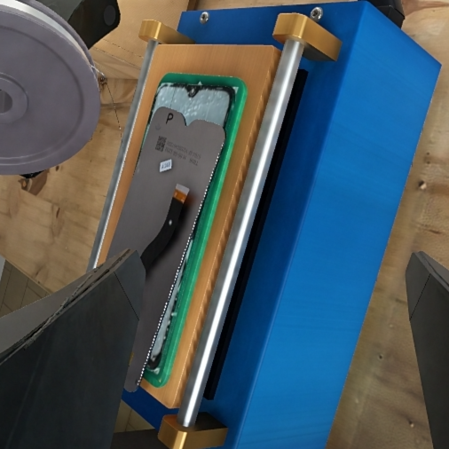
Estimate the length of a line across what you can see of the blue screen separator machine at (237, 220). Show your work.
True size ~ 22.8 cm
Edges: (168, 447), (304, 4)
Size in the image = sqrt((304 - 168)**2 + (447 - 4)**2) = 463 px
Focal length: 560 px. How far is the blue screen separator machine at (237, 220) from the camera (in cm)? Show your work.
Distance from the camera = focal length * true size / size in the image = 560 * 22.8 / 463 = 27.6 cm
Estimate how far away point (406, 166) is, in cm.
34.3
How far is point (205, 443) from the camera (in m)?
0.292
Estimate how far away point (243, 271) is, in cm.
30.6
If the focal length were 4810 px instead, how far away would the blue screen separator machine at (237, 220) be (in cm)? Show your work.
Distance from the camera = focal length * true size / size in the image = 4810 * 22.8 / 463 = 236.9 cm
